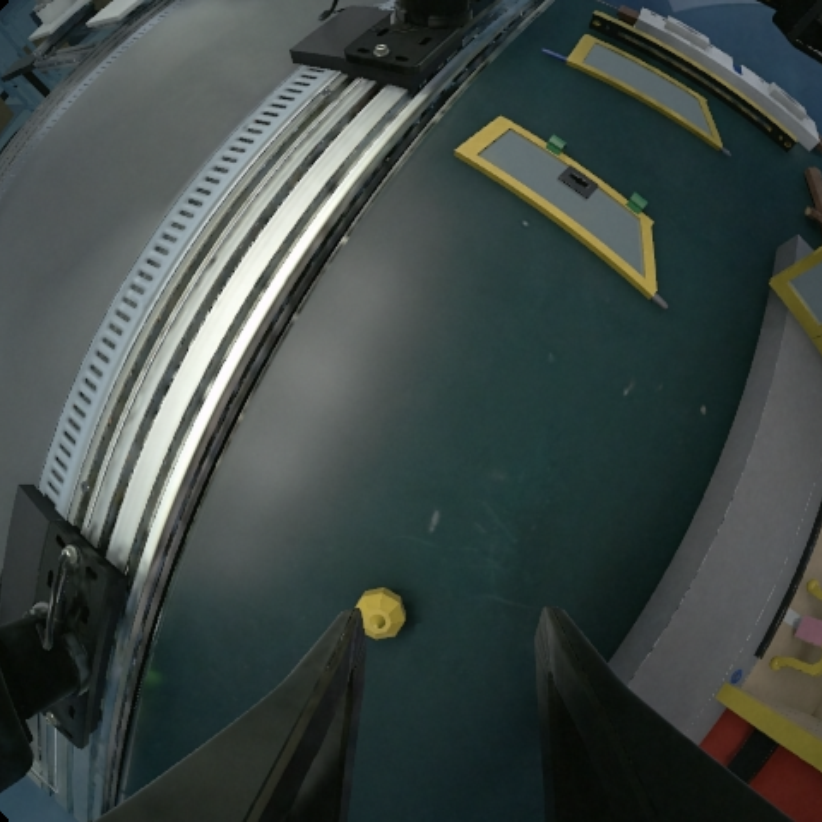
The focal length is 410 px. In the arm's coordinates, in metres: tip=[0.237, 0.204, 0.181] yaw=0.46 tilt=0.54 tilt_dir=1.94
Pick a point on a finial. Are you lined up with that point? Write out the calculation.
Finial: at (374, 608)
Where the gripper would land: (435, 540)
Error right in the image ~ -0.031 m
Error up in the image ~ -0.031 m
Image right, in the arm's axes = (cos(yaw), sin(yaw)) = (cos(0.46), sin(0.46)) = (0.896, 0.444)
Image up, in the arm's axes = (-sin(yaw), cos(yaw)) = (-0.444, 0.896)
Move = error right * image right + error up * image up = -0.031 * (0.896, 0.444) + (-0.031) * (-0.444, 0.896) = (-0.014, -0.042) m
Goal = tip + move = (0.237, 0.204) + (-0.014, -0.042) = (0.223, 0.162) m
Distance to move = sqrt((-0.014)**2 + (-0.042)**2) = 0.044 m
Lined up (within 0.02 m)? 0.044 >= 0.02, so no
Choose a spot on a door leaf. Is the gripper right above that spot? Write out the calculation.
Door leaf: at (518, 172)
Where the gripper would land: (435, 540)
Error right in the image ~ 0.055 m
Error up in the image ~ 0.239 m
Image right, in the arm's axes = (cos(yaw), sin(yaw)) = (cos(0.46), sin(0.46)) = (0.896, 0.444)
Image up, in the arm's axes = (-sin(yaw), cos(yaw)) = (-0.444, 0.896)
Move = error right * image right + error up * image up = 0.055 * (0.896, 0.444) + 0.239 * (-0.444, 0.896) = (-0.057, 0.239) m
Goal = tip + move = (0.237, 0.204) + (-0.057, 0.239) = (0.180, 0.443) m
Distance to move = sqrt((-0.057)**2 + 0.239**2) = 0.246 m
Lined up (within 0.02 m)? 0.246 >= 0.02, so no
